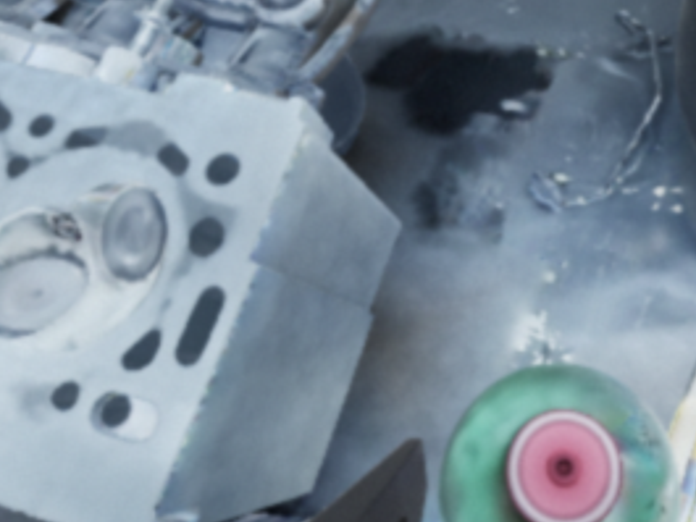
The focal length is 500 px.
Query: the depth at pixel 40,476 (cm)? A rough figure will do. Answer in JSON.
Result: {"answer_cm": 22}
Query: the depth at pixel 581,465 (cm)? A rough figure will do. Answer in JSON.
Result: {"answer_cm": 10}
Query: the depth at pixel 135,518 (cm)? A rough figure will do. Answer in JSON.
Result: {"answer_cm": 20}
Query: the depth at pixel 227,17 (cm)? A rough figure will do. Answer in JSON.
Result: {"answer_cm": 31}
